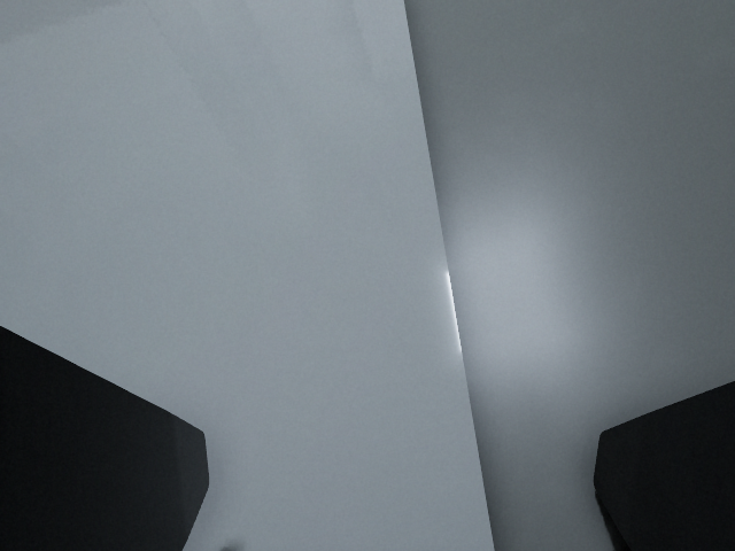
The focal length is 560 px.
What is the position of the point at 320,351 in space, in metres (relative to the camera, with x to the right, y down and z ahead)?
(-0.011, 0.018, 0.131)

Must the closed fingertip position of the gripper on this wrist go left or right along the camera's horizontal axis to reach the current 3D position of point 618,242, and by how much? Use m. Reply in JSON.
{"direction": "right", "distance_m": 0.054}

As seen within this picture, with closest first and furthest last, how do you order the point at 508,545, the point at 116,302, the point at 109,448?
the point at 109,448 → the point at 508,545 → the point at 116,302

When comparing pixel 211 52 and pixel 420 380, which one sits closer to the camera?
pixel 420 380

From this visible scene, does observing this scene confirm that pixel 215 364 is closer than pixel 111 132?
Yes

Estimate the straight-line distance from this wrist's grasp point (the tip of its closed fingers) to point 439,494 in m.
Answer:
0.01

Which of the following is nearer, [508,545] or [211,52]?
[508,545]

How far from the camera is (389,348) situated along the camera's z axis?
0.418ft

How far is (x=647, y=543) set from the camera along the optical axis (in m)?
0.09

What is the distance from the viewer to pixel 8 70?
26.8cm

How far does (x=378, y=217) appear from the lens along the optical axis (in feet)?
0.50

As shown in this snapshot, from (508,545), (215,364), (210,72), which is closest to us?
(508,545)

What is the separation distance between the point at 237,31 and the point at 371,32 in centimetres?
6.3

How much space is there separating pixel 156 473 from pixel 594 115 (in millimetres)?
147

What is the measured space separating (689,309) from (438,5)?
0.15 m

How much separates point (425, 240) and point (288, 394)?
5.1 centimetres

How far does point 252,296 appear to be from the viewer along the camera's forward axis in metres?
0.15

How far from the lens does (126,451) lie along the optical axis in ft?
0.23

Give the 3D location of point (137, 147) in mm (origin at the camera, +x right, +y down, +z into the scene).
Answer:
(-83, -46, 201)

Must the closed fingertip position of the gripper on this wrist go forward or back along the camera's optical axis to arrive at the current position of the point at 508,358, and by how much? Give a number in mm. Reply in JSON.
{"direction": "forward", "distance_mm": 22}

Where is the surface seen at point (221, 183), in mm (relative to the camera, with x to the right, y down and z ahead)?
(-46, -29, 178)

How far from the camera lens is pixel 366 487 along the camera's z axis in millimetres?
110

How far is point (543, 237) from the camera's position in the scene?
0.14 meters

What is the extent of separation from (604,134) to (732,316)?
0.205ft

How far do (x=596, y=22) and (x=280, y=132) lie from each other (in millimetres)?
112

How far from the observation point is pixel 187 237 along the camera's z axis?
0.547ft

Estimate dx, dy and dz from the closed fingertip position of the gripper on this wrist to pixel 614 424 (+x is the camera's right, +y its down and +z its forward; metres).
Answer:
(0.043, -0.004, 0.008)
